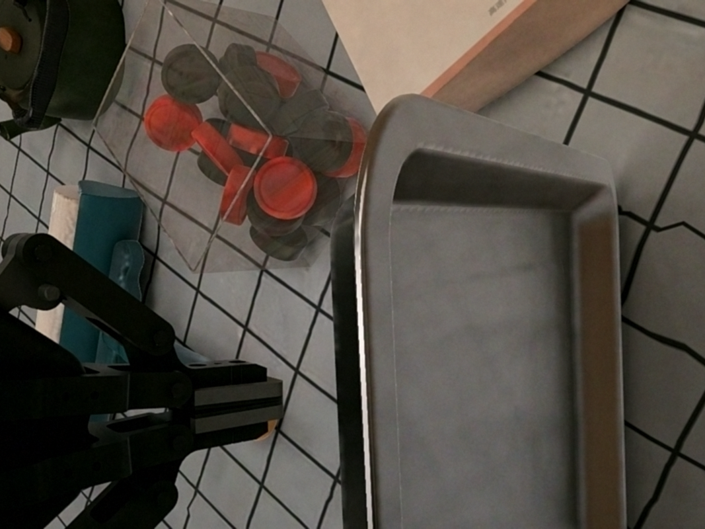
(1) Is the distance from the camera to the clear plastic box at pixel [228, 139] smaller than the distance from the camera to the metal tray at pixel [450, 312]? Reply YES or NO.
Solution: NO
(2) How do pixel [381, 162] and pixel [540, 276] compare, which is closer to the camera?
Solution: Pixel [381, 162] sits closer.
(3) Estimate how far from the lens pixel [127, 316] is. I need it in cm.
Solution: Roughly 28.6 cm.
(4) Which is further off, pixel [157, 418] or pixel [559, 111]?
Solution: Pixel [559, 111] lies farther out.
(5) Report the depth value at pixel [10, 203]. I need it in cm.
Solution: About 68.6 cm from the camera.
